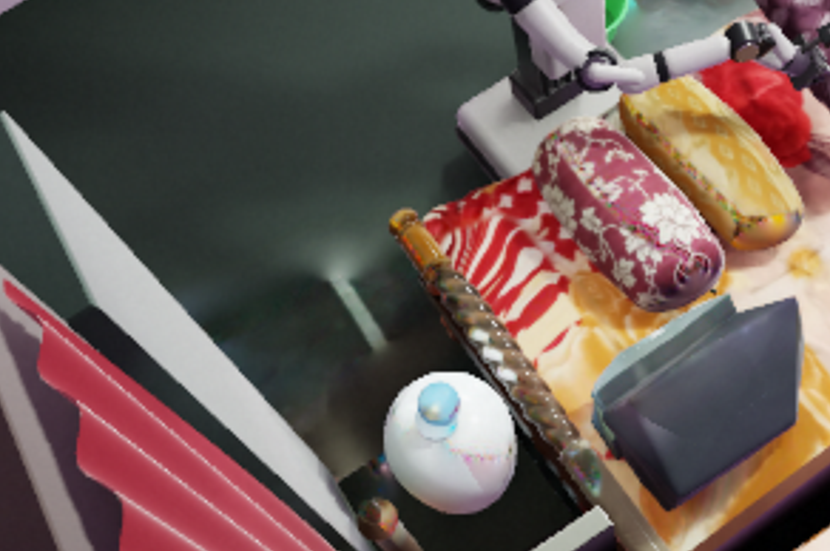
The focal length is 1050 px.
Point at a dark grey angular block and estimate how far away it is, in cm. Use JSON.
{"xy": [723, 396], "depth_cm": 187.2}
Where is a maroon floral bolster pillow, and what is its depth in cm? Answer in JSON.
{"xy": [595, 191], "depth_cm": 222.2}
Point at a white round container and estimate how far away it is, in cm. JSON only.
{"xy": [427, 424], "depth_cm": 205.1}
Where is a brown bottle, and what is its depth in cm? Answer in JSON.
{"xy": [399, 543], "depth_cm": 205.4}
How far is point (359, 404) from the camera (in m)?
2.75
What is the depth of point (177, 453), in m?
1.05
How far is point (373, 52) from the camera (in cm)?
333.2
